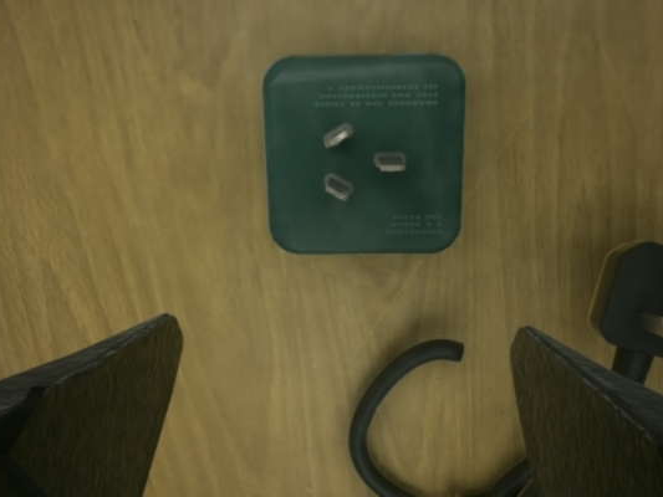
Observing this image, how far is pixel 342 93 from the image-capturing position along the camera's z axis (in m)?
0.163

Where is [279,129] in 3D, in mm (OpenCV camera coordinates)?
(-14, -33, 167)

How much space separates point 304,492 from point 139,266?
0.121m

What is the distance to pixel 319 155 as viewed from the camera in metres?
0.168

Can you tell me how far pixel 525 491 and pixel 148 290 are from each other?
0.165 m

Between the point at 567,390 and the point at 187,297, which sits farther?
the point at 187,297

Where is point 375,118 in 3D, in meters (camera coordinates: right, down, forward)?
(0.012, -0.036, 0.164)

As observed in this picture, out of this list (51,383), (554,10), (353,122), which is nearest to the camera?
(51,383)

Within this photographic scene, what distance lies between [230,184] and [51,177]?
0.225 feet

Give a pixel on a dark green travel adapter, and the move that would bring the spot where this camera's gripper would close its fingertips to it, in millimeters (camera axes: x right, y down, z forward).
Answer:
[383, 165], offset (10, -35, 7)

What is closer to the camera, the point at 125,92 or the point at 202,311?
the point at 125,92

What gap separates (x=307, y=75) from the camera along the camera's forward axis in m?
0.162

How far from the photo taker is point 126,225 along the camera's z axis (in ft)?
0.771

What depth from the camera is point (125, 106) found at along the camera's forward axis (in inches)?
8.79

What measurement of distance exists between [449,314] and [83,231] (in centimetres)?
14.8

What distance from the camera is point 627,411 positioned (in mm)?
87

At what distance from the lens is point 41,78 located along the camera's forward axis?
22.2 centimetres

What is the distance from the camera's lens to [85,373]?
0.326 feet
